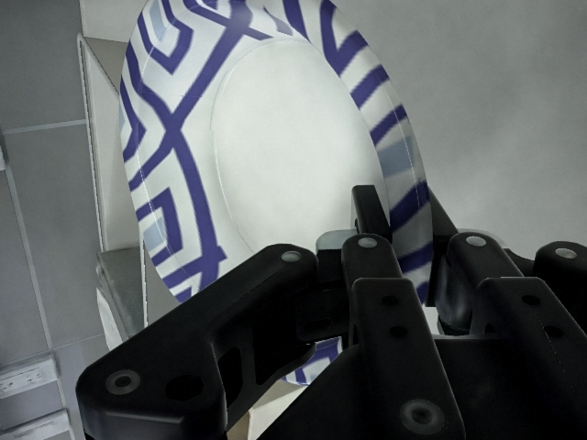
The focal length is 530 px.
Q1. Range to the point at <524, 394>?
A1. The camera is 0.08 m from the point at <524, 394>.

Q2. Let me check the distance from the point at <421, 374> to the point at <13, 218>.
A2. They're about 0.69 m apart.

Q3. Is the point at <506, 31> farther from the camera than the point at <421, 374>?
A3. yes

